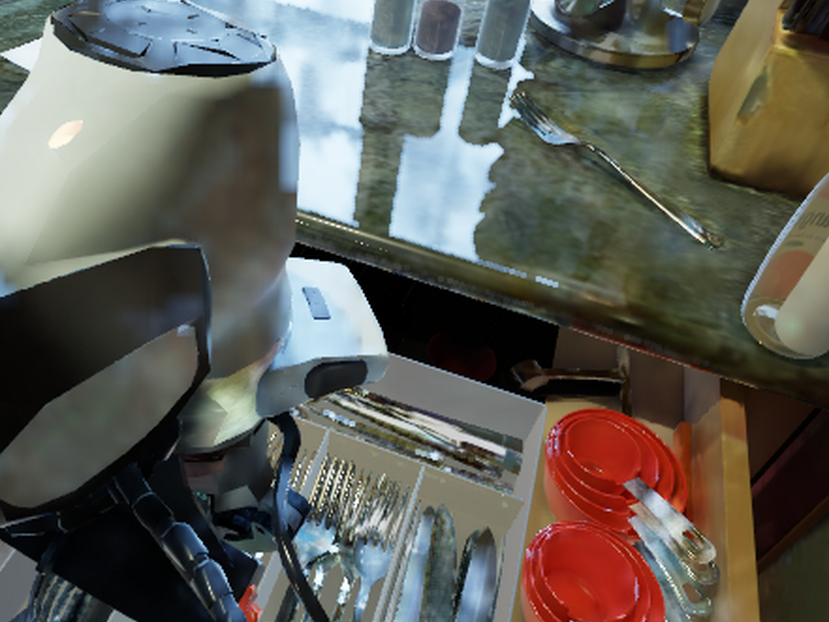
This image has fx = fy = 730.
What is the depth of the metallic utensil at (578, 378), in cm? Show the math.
Actual span: about 10.0 cm
Edge pixels: (506, 378), (625, 378)
Span in pixels = 625 - 506 = 119 px
Depth = focal length * actual span / span in pixels = 730 * 10.0 / 119 = 61.3 cm
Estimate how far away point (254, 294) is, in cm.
26.7
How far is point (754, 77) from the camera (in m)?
0.541
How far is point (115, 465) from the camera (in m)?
0.222
